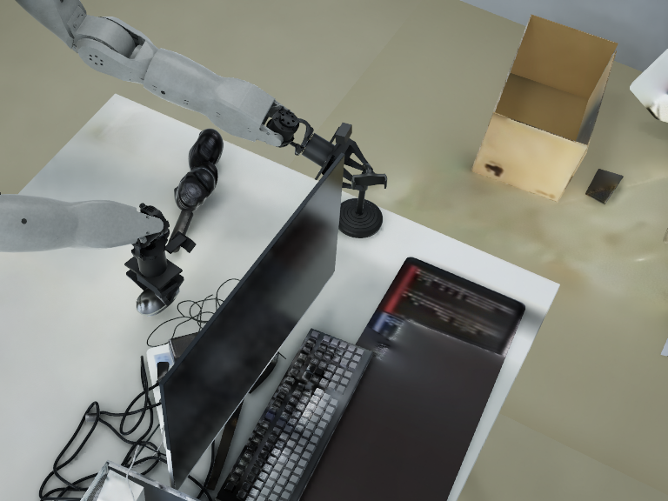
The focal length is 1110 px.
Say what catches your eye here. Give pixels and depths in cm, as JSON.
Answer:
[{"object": "keyboard", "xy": [281, 475], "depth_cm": 213.0}, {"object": "black desk stand", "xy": [353, 215], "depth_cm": 255.9}, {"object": "monitor", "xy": [257, 303], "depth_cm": 201.2}, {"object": "brown cardboard box", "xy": [555, 78], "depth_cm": 401.2}]

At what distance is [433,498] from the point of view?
7.043ft

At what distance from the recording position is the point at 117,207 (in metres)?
2.095

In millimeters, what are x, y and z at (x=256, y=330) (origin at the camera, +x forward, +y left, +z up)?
(2068, 145, -149)

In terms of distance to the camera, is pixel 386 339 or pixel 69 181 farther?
pixel 69 181

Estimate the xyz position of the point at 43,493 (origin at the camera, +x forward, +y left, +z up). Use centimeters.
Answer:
(209.3, 54.6, -45.7)

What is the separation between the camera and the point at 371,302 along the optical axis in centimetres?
243.8

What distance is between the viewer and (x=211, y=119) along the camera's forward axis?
8.084 ft

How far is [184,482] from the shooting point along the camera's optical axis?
2131mm

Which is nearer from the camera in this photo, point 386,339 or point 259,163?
point 386,339

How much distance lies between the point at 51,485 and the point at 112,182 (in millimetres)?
781

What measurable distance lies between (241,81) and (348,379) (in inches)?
27.59

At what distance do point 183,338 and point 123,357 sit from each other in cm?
14.0

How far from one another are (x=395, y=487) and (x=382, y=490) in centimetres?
2.6

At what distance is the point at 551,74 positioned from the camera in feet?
13.144

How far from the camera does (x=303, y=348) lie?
7.639 feet

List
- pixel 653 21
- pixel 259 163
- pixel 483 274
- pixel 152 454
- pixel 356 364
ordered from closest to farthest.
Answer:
pixel 152 454 → pixel 356 364 → pixel 483 274 → pixel 259 163 → pixel 653 21

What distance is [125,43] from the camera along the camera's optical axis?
2434 mm
